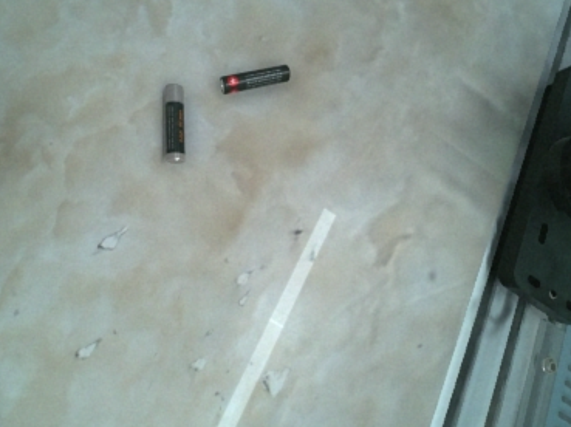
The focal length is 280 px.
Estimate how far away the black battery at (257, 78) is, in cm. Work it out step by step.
Physical span ≈ 4.5 cm
Edges: (219, 86), (290, 72)
Span in pixels = √((290 - 219)² + (86 - 72)²) = 72 px
Depth = focal length × physical span / span in pixels = 280 × 4.5 / 72 = 17.5 cm
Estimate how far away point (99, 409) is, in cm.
13.3
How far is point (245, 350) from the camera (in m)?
0.15
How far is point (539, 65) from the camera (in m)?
0.24
